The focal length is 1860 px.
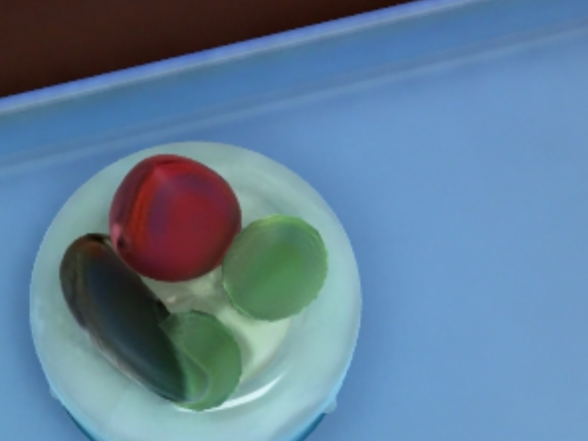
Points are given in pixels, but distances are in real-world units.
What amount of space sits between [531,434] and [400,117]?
0.255 feet

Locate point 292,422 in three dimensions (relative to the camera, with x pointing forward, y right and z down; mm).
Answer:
(370, 0, 40)

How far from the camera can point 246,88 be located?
0.420 m

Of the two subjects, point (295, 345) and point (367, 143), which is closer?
point (295, 345)

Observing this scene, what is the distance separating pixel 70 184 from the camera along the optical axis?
16.39 inches

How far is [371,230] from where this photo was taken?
0.415m

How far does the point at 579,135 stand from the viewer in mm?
424

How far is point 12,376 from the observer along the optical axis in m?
0.403

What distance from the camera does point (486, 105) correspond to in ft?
1.395

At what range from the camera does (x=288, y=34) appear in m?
0.413

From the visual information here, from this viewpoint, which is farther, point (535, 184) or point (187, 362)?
point (535, 184)

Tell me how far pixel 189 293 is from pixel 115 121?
0.067m

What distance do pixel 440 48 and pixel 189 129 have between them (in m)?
0.060

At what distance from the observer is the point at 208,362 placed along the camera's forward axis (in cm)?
35.6

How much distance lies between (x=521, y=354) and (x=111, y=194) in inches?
3.86

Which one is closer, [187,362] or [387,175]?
[187,362]

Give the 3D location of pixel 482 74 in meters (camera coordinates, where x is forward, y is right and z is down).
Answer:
(0.428, 0.043, -0.034)

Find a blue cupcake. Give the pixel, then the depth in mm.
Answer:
(220, 254), 359 mm
